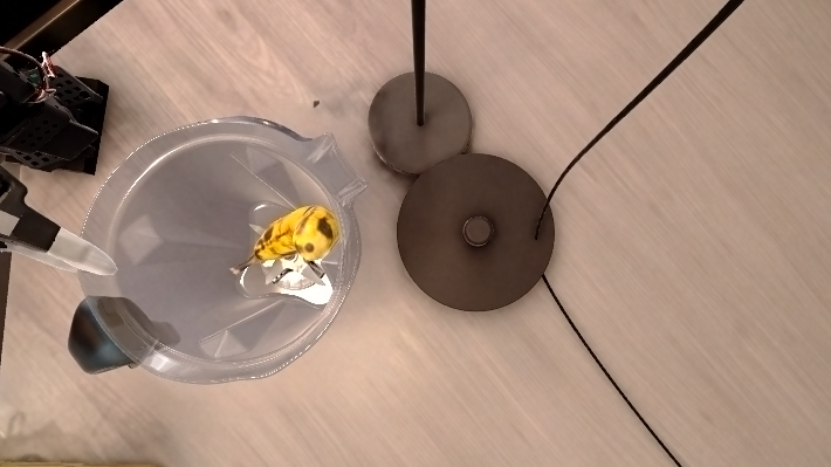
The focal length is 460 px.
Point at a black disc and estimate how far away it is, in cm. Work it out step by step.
Position in the image: (465, 207)
Opposite edges: (396, 232), (554, 232)
Span in the image = 554 − 396 = 158 px
Real span ≈ 17.5 cm
Distance = focal length × real span / span in the image = 460 × 17.5 / 158 = 50.9 cm
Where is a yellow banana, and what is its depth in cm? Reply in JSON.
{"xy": [303, 231], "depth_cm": 33.4}
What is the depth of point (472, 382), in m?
0.519
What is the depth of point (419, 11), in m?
0.280
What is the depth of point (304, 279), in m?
0.487
